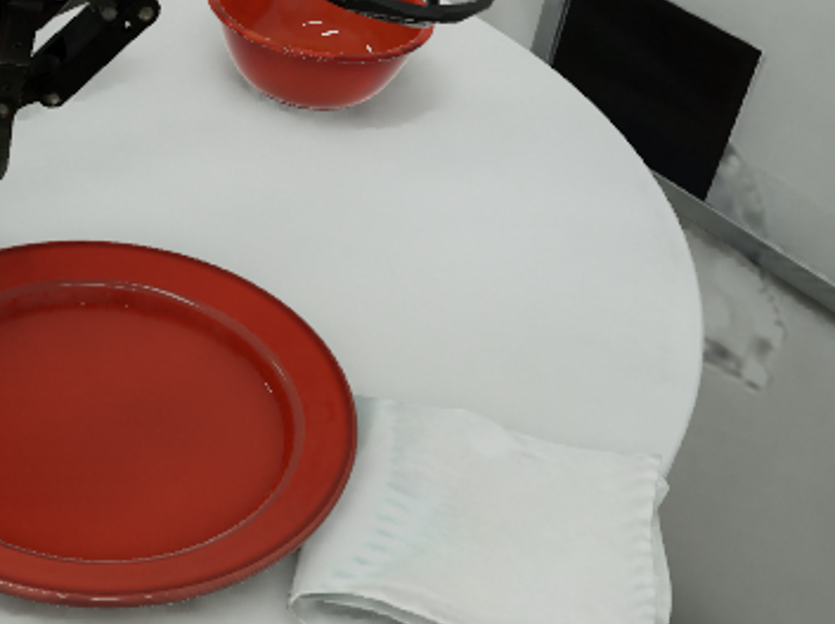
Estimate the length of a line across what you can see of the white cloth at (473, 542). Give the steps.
Real size ≈ 16.2 cm
Opposite edges: (336, 505), (671, 597)
Size in the image = √((671 - 336)² + (597 - 505)²) = 347 px
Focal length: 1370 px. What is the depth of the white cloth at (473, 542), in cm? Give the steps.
Distance from the camera = focal length × real size / size in the image = 1370 × 16.2 / 347 = 64.0 cm
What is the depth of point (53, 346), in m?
0.733
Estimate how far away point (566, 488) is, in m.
0.674
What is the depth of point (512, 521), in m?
0.654
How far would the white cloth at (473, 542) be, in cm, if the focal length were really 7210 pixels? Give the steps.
Distance from the camera = focal length × real size / size in the image = 7210 × 16.2 / 347 = 336.6 cm
